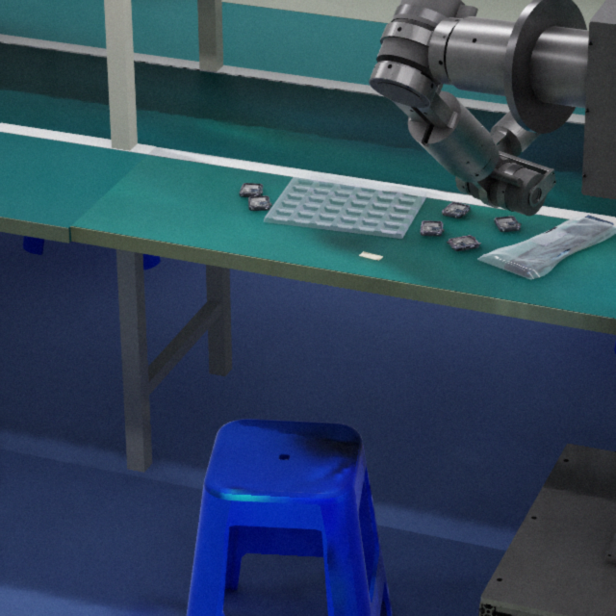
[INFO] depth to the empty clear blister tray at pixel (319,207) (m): 4.49
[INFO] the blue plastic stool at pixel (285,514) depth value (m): 4.22
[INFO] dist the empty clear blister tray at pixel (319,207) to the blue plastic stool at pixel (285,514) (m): 0.61
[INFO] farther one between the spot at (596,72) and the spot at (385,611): spot at (385,611)
